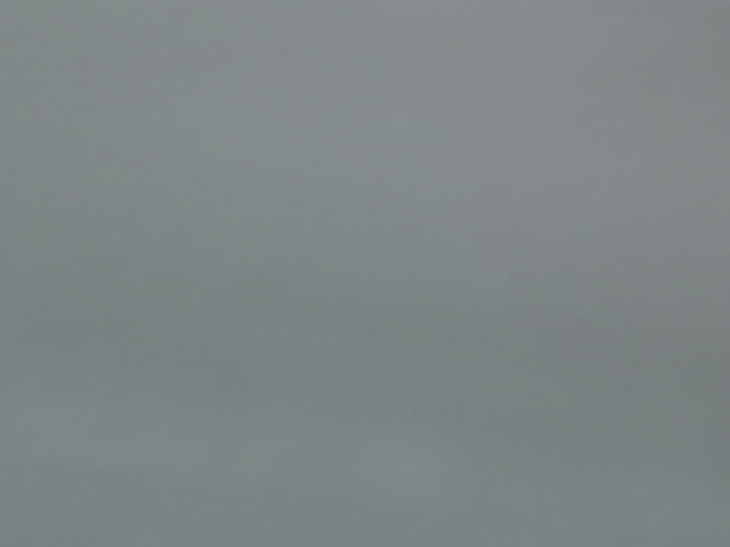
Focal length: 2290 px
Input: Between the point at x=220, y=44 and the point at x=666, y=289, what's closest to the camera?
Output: the point at x=666, y=289
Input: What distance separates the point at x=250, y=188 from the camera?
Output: 171 mm
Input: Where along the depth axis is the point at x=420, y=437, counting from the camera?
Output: 160 mm
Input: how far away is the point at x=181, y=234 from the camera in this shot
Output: 170 mm
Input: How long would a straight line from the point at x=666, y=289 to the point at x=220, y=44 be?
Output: 46 mm
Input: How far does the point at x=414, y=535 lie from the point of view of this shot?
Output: 162 mm
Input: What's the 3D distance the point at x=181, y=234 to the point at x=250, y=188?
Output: 6 mm
